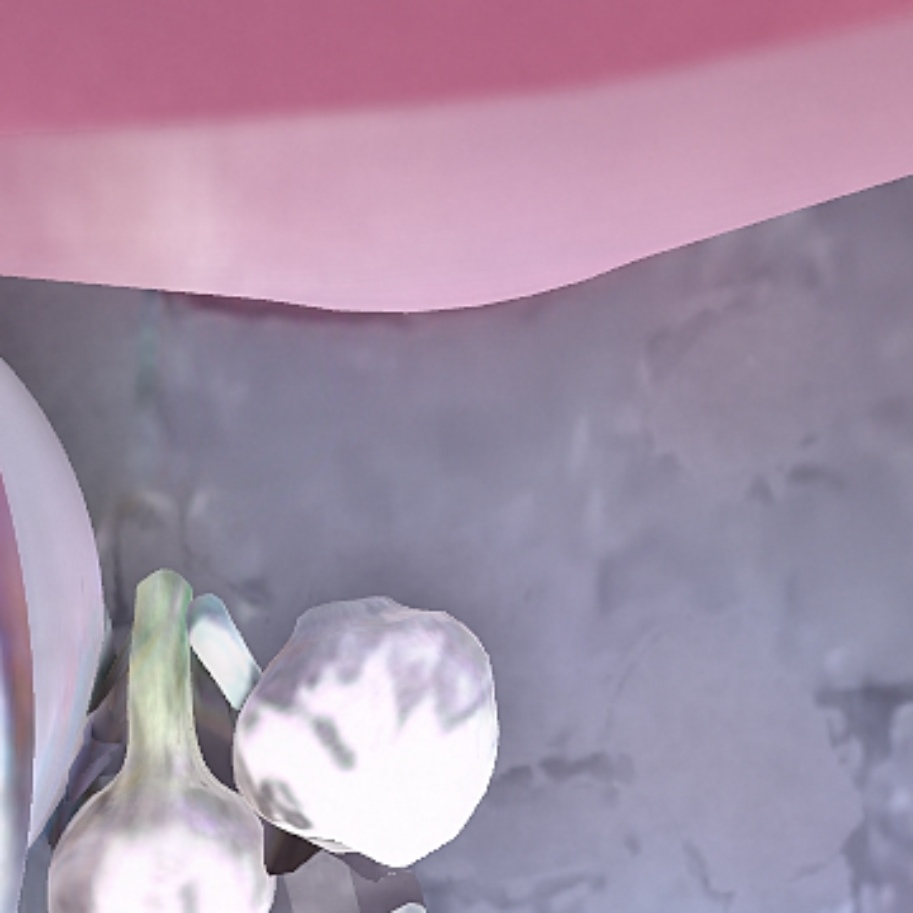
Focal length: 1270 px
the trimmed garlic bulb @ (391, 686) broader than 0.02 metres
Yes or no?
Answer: yes
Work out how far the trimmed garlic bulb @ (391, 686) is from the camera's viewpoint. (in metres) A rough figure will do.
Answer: 0.22
